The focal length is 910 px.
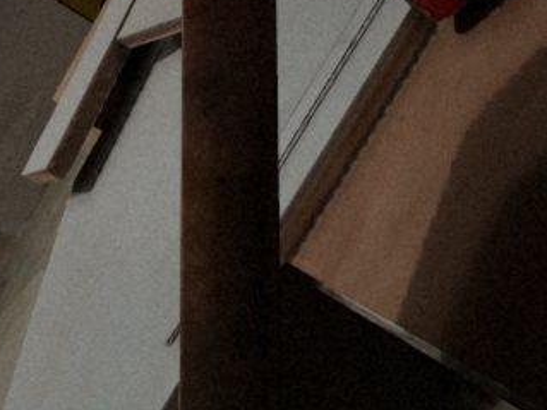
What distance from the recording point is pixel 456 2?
368 mm

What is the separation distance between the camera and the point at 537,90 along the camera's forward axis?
315 mm

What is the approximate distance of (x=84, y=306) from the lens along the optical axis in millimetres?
609

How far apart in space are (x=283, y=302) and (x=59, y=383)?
0.20 metres

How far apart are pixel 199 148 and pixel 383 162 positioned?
25.9 centimetres

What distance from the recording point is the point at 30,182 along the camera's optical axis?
1.95 metres

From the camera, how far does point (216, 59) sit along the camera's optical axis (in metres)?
0.13

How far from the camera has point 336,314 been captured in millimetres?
630

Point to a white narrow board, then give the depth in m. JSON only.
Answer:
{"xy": [54, 148], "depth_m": 0.779}

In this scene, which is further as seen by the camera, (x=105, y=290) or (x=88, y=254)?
(x=88, y=254)

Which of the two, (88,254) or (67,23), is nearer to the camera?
(88,254)

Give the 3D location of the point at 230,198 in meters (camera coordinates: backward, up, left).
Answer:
(-0.128, 0.001, 0.006)

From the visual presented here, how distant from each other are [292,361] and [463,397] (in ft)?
0.64

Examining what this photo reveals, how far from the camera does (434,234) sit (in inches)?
12.73

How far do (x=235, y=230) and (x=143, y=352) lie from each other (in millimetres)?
356

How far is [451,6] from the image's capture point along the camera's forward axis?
36.9 cm

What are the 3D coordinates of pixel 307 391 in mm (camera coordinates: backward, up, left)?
(-611, -127, -23)
